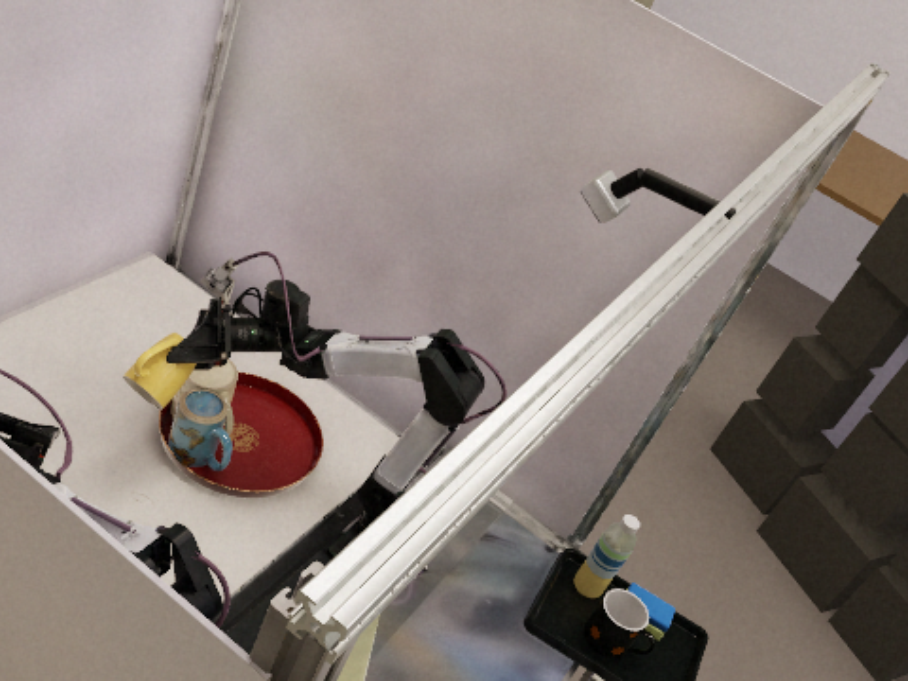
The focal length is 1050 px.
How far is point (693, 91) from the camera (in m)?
1.57
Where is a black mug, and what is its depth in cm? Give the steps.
Location: (617, 615)
Opposite edges: (613, 590), (622, 656)
Span in pixels = √((622 - 613)² + (656 - 590)²) = 67 px
Real span ≈ 11.0 cm
Distance = focal length · real span / span in pixels = 1050 · 11.0 / 67 = 172.4 cm
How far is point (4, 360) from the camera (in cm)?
190.2
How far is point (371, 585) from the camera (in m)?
0.50
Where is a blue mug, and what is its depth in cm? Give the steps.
Location: (192, 437)
Opposite edges: (197, 466), (208, 389)
Span in pixels = √((208 - 197)² + (466 - 389)²) = 78 px
Real span ≈ 13.7 cm
Distance = focal length · real span / span in pixels = 1050 · 13.7 / 78 = 184.4 cm
